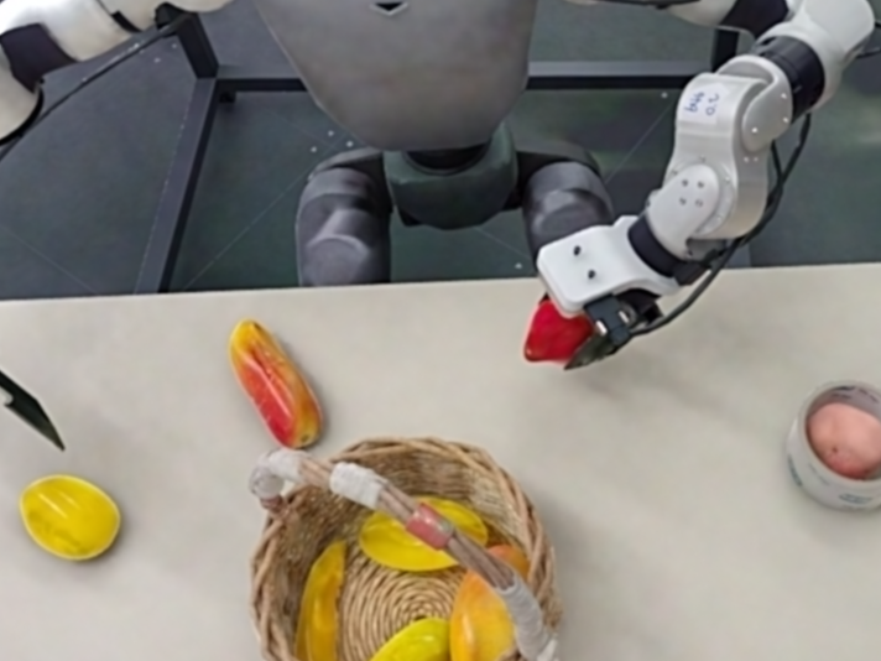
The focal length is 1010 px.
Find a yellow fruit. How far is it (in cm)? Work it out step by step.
Position in the image: (61, 505)
Edge pixels: (22, 494), (112, 538)
Size in pixels = √((112 − 22)² + (538 − 494)²) = 100 px
True size ≈ 7.2 cm
Distance from the camera = focal length × true size / size in pixels = 1010 × 7.2 / 100 = 72.7 cm
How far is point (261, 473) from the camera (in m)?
0.57
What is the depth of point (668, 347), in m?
0.84
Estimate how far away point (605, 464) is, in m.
0.79
